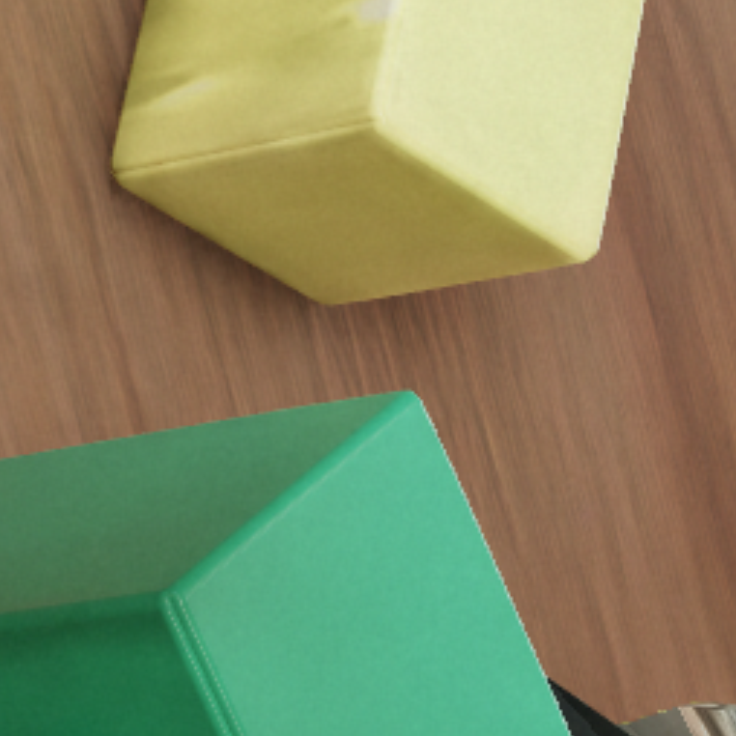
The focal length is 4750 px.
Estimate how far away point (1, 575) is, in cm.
29.4
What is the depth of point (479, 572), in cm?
29.7
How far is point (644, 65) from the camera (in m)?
0.44
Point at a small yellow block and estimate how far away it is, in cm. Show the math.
Pixel: (415, 91)
Opposite edges: (145, 10), (625, 106)
Span in pixels = √((625 − 145)² + (106 − 10)²) = 490 px
Real span ≈ 4.0 cm
Distance = focal length × real span / span in pixels = 4750 × 4.0 / 490 = 38.8 cm
